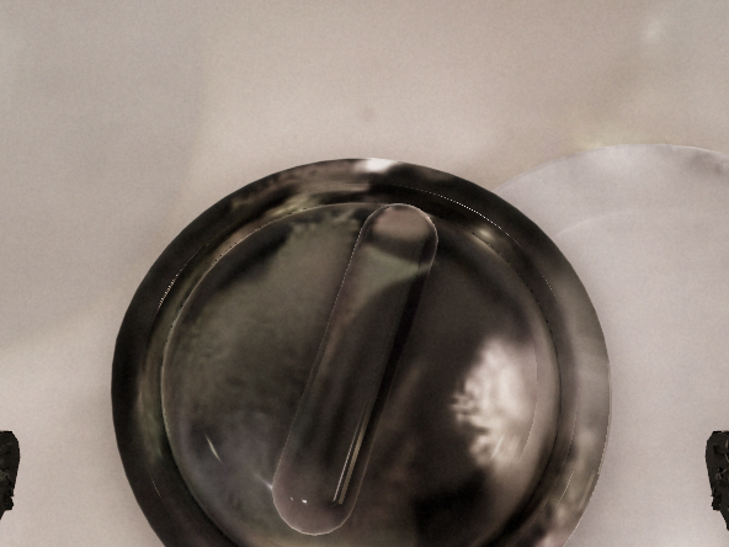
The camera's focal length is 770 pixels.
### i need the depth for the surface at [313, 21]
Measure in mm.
~165 mm

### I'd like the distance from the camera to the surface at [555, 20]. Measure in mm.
~165 mm

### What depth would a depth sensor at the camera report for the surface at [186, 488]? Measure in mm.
~125 mm

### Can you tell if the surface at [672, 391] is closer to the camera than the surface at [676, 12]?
yes

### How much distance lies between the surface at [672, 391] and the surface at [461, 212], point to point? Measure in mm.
~53 mm

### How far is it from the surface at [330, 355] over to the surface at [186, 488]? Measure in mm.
~35 mm

